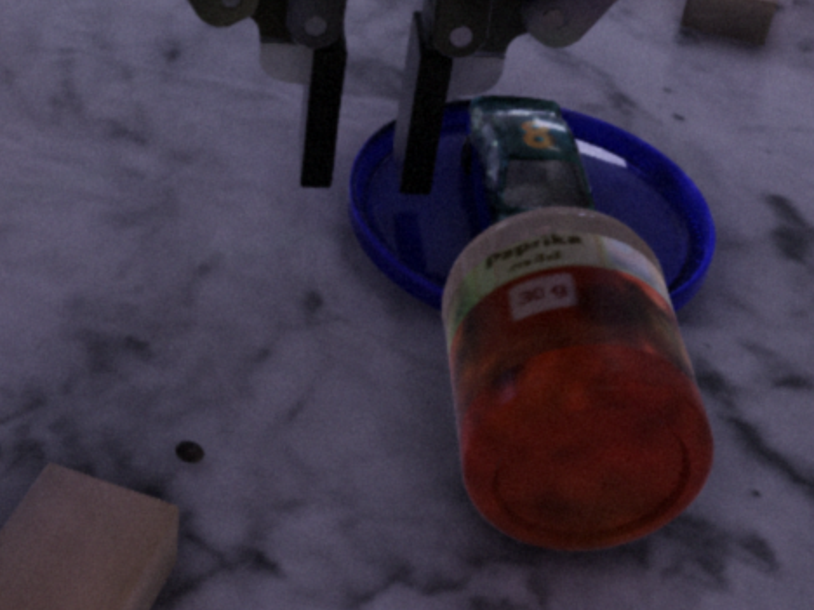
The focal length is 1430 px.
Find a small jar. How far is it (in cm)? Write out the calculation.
Position in the image: (529, 313)
Opposite edges: (445, 335), (667, 289)
Size in the image = sqrt((667 - 445)**2 + (335 - 289)**2) = 227 px
Physical size ~ 4.2 cm
Depth = focal length * physical size / size in the image = 1430 * 4.2 / 227 = 26.5 cm
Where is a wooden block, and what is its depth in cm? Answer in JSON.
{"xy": [94, 577], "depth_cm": 23.1}
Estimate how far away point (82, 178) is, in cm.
34.5
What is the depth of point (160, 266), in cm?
32.0
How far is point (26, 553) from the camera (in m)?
0.234
